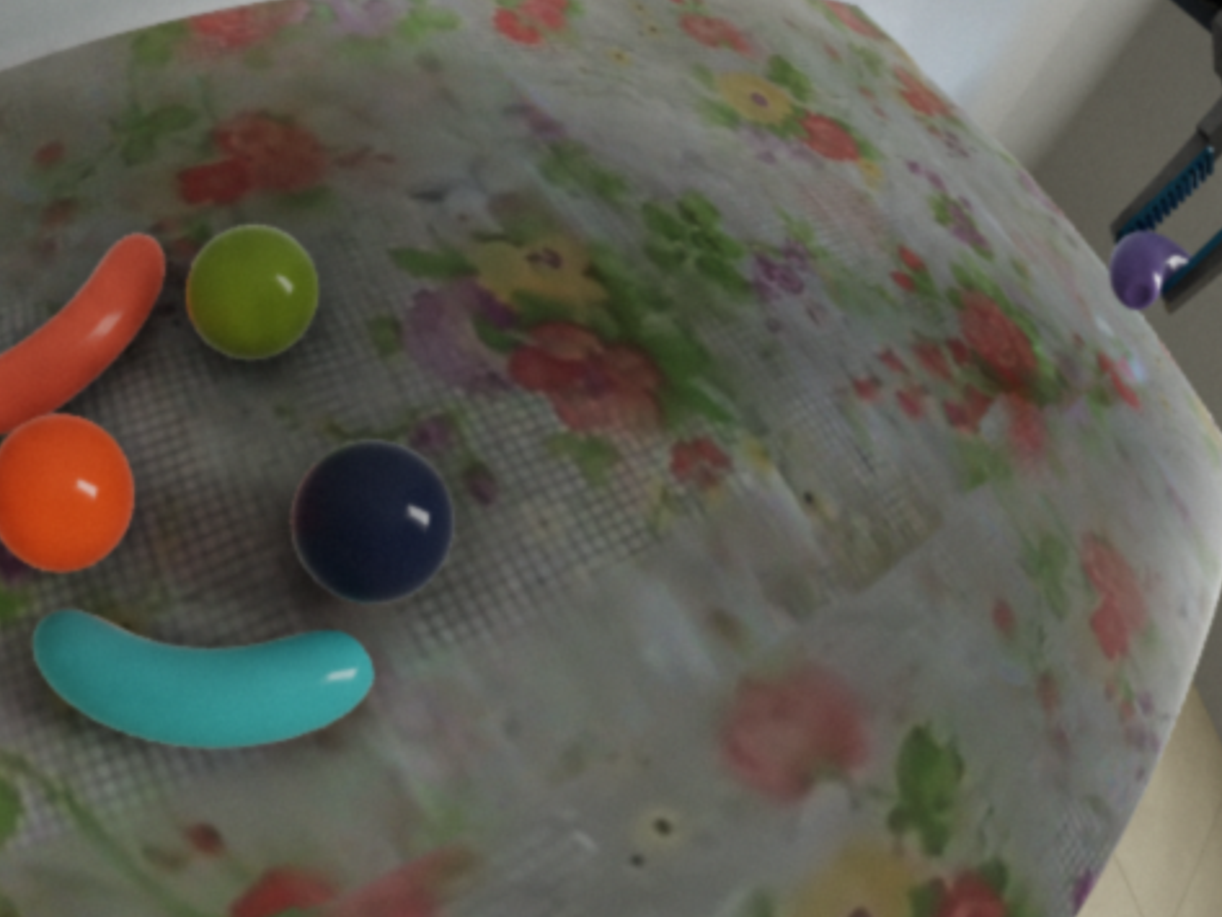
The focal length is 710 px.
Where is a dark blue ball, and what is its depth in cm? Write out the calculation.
Location: (352, 507)
Edges: (373, 439), (373, 603)
Size in pixels = 603 − 439 = 164 px
Actual size ≈ 3.1 cm
Distance = focal length × actual size / size in pixels = 710 × 3.1 / 164 = 13.4 cm
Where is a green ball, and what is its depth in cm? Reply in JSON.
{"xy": [249, 306], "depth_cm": 14.9}
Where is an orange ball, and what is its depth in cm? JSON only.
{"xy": [42, 481], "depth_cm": 11.3}
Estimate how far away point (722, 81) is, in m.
0.302
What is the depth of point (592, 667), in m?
0.151
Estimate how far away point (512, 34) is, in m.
0.274
